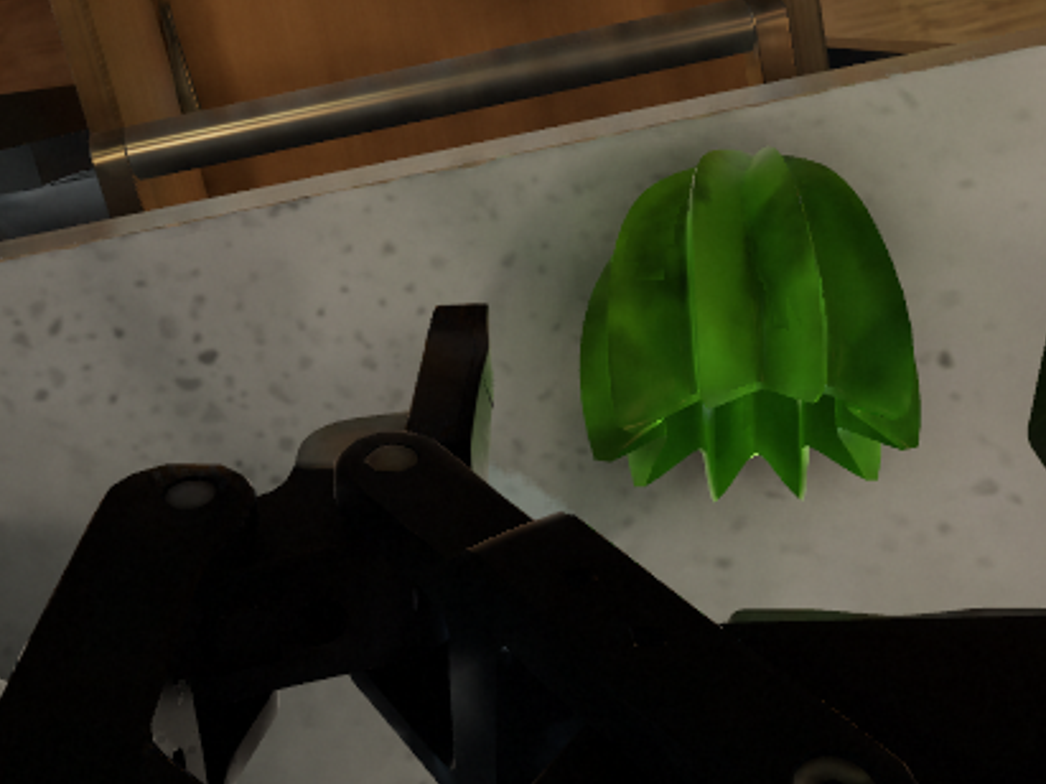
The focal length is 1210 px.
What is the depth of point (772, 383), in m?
0.181
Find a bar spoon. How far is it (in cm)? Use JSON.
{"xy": [181, 77], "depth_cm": 50.7}
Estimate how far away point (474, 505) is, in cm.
11.2
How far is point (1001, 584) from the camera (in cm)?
25.5
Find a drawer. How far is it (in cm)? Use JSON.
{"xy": [716, 34], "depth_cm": 29.0}
